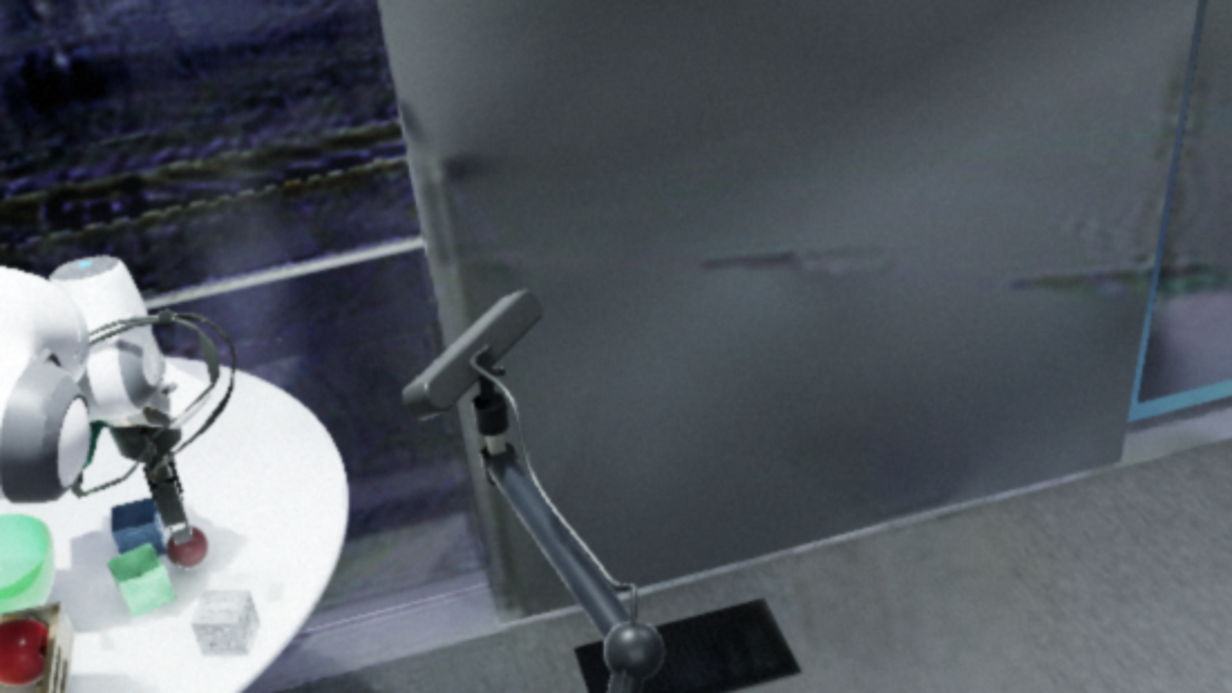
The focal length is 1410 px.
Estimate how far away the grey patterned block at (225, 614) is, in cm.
160.8
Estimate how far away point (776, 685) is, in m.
2.923
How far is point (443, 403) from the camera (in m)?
1.135
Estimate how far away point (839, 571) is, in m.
3.171
